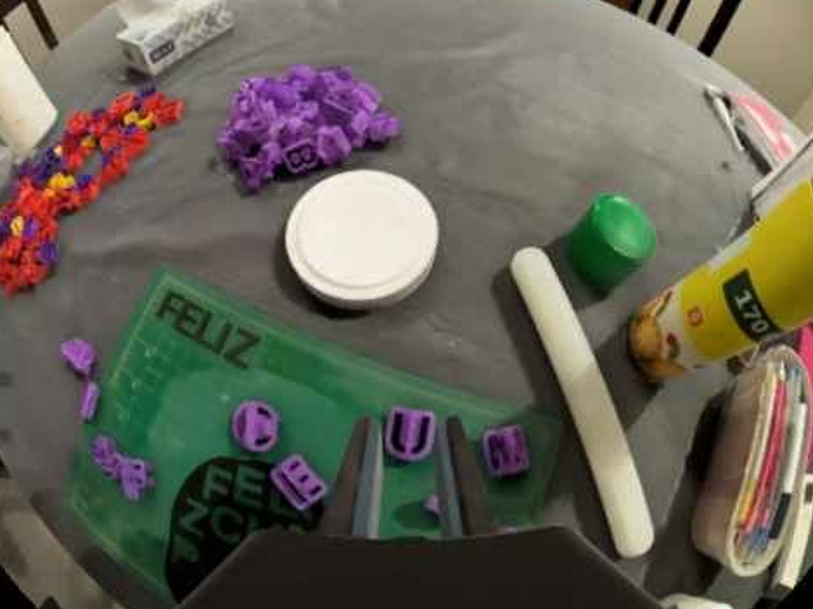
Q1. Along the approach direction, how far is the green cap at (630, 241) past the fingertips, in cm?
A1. 11.4

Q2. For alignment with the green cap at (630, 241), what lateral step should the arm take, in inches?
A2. 5.8 right

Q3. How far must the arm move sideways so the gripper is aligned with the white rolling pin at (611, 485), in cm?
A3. 11.7 right

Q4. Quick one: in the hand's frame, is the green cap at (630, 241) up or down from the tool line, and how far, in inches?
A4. 2.1 up

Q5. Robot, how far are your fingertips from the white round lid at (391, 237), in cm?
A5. 14.5

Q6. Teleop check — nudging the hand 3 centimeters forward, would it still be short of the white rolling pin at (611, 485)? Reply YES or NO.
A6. YES.

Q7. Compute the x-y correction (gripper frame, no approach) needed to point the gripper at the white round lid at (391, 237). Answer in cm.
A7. 1.0 left, 5.1 up

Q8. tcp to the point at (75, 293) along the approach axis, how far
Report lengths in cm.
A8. 11.3

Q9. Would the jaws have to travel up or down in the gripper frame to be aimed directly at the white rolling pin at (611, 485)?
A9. down

